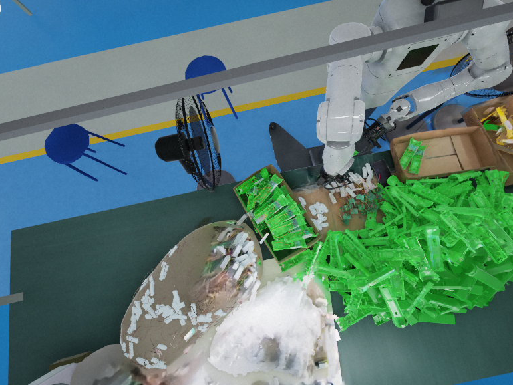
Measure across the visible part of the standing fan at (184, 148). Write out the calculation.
Physical size ≈ 27.8 cm
Endpoints: (159, 159), (217, 136)
Size in the image = sqrt((217 - 159)^2 + (159 - 136)^2) = 62 px
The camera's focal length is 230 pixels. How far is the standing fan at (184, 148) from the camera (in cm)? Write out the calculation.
Depth = focal length * physical size / size in the image = 230 * 27.8 / 62 = 103.1 cm
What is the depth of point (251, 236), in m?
1.054
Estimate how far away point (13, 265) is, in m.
1.158
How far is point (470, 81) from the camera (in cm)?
89.8
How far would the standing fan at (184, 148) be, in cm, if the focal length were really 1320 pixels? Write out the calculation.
Depth = focal length * physical size / size in the image = 1320 * 27.8 / 62 = 591.9 cm
